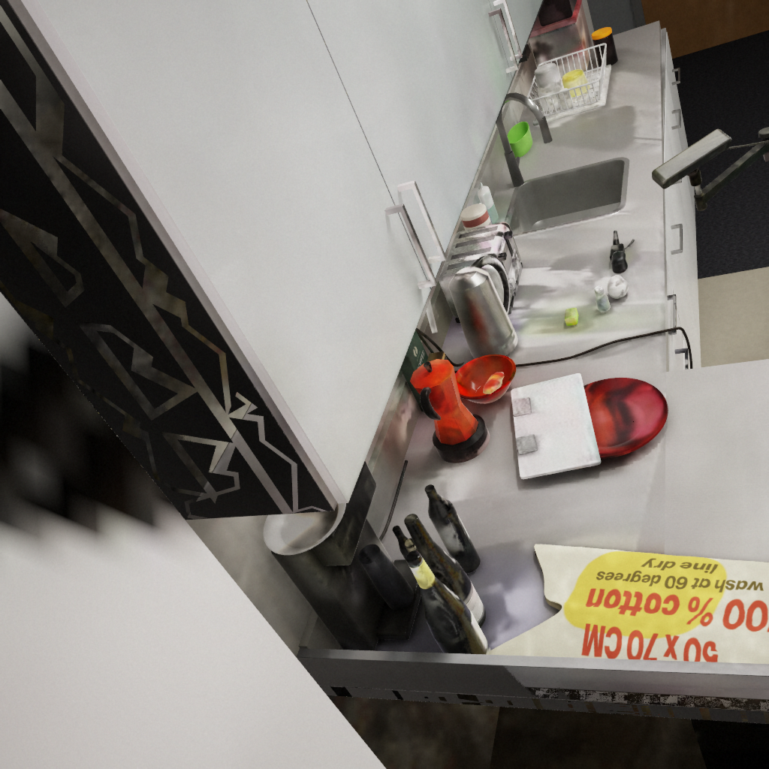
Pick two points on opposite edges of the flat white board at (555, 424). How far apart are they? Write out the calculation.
Actual size ≈ 17.1 cm
Edges: (515, 433), (590, 418)
Size in pixels = √((590 - 515)² + (433 - 418)²) = 76 px
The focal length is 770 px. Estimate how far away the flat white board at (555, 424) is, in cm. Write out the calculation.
Distance = focal length · actual size / size in pixels = 770 · 17.1 / 76 = 173.3 cm
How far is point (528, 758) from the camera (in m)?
2.15
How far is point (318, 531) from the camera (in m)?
1.32
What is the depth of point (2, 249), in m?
0.92
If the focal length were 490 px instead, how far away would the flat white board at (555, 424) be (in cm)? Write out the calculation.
Distance = focal length · actual size / size in pixels = 490 · 17.1 / 76 = 110.2 cm
